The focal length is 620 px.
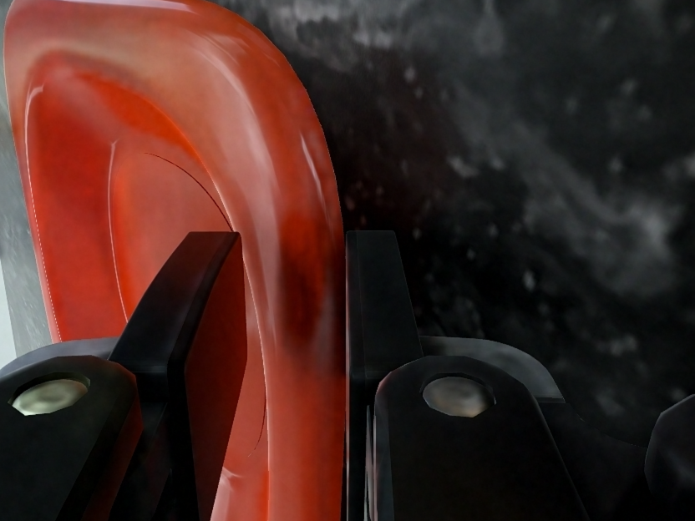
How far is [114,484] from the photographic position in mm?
40

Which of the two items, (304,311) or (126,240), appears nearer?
(304,311)

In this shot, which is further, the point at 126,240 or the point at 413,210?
the point at 126,240

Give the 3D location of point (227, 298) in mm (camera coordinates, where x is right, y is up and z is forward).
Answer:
(-15, -5, 76)

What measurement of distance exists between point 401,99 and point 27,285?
0.268 m

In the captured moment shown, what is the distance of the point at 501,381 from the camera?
46mm

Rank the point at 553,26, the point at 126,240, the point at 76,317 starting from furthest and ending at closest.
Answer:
1. the point at 76,317
2. the point at 126,240
3. the point at 553,26

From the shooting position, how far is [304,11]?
0.095 m

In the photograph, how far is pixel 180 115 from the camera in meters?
0.100

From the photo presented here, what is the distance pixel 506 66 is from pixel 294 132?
2.7 cm

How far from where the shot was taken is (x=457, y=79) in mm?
77

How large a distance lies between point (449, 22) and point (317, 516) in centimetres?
7.7

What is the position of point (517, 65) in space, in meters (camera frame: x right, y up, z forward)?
(0.019, 0.022, 0.070)

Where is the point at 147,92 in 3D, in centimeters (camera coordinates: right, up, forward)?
(-3.5, 3.0, 10.8)

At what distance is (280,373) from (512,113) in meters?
0.052

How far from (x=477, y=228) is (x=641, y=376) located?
0.085 feet

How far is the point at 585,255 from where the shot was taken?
0.229 ft

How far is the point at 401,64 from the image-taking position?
8.3cm

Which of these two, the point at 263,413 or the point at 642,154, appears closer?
the point at 642,154

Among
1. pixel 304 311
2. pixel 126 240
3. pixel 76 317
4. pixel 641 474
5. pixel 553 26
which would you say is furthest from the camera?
pixel 76 317

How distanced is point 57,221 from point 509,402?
0.572ft

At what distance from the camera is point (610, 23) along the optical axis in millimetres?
61

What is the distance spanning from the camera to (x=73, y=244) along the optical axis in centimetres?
18.8
